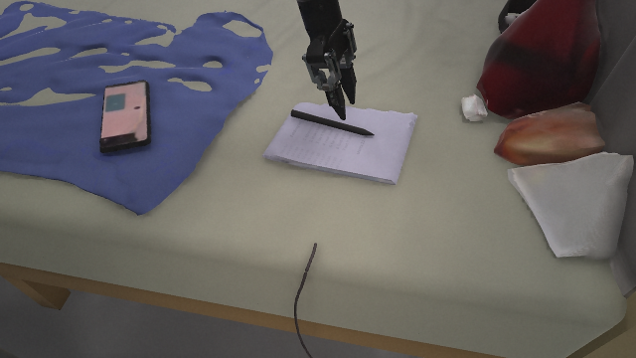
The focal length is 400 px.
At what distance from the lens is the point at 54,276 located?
708 millimetres

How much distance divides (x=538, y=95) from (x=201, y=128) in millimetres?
532

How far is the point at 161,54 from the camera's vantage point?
0.786 m

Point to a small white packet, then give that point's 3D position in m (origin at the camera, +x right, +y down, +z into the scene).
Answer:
(474,113), at (0.254, -0.106, 0.653)

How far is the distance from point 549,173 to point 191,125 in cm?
53.7

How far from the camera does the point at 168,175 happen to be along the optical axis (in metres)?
0.591

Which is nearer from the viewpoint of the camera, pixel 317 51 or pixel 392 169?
pixel 317 51

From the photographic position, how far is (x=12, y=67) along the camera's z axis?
764 mm

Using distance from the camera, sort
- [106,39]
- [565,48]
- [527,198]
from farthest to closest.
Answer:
1. [106,39]
2. [565,48]
3. [527,198]

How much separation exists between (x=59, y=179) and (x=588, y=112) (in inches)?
30.69

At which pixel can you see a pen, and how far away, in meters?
(334, 123), 0.635 meters

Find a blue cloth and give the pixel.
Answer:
[182, 122]

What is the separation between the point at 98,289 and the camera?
2.345 feet

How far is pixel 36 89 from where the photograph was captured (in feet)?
2.370

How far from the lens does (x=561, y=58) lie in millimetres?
599

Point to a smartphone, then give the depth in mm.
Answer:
(125, 105), 667 mm

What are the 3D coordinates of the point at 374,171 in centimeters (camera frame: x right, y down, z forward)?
(8.1, -1.1, 58.1)

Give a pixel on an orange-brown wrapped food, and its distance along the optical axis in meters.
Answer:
[556, 133], 0.578 meters

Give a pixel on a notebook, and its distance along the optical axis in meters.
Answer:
(323, 150), 0.609 meters

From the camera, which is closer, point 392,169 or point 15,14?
point 392,169

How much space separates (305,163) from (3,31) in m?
0.747

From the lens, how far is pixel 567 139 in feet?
1.854

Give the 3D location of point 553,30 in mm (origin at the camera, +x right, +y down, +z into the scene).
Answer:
(371, -234, 634)
